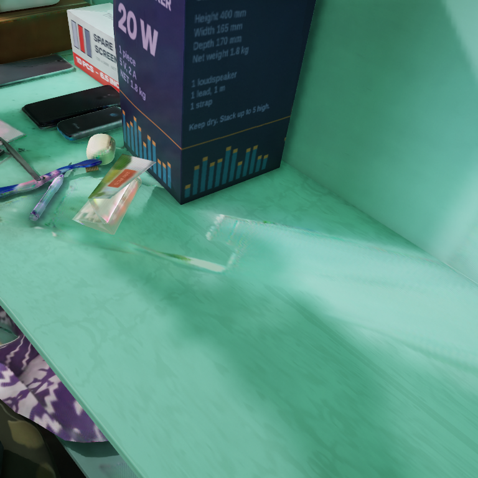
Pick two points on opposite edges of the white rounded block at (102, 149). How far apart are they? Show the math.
True size ≈ 4.2 cm
Edges: (86, 149), (115, 149)
Size in pixels = 115 − 86 = 29 px
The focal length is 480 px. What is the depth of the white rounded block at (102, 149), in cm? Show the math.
Depth = focal length × true size / size in pixels = 480 × 4.2 / 29 = 69.5 cm
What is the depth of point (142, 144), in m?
0.698
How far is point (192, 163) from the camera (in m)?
0.636
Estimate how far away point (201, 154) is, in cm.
63.7
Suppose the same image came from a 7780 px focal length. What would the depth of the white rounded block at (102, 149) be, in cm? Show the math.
Depth = focal length × true size / size in pixels = 7780 × 4.2 / 29 = 1126.8 cm
